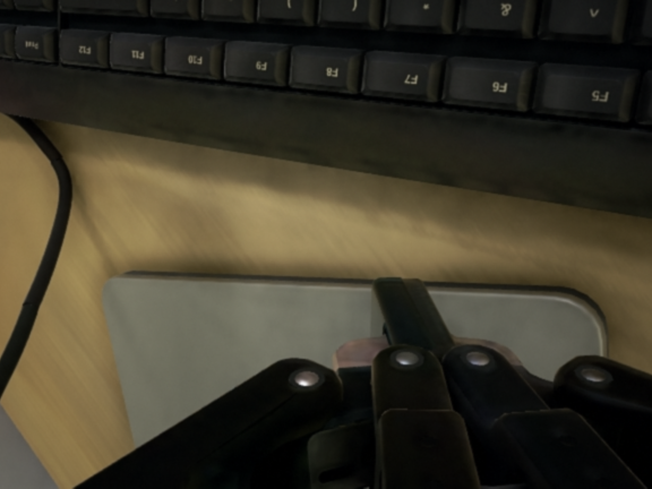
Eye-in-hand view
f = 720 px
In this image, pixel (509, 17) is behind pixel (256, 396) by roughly fifty millimetres.
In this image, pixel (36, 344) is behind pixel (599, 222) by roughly one hundred thirty-five millimetres.
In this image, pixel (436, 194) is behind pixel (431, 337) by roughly seventy-five millimetres.
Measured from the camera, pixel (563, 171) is one hundred seventy millimetres away.
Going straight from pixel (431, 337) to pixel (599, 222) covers eighty millimetres.
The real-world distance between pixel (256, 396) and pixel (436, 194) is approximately one hundred sixteen millimetres.
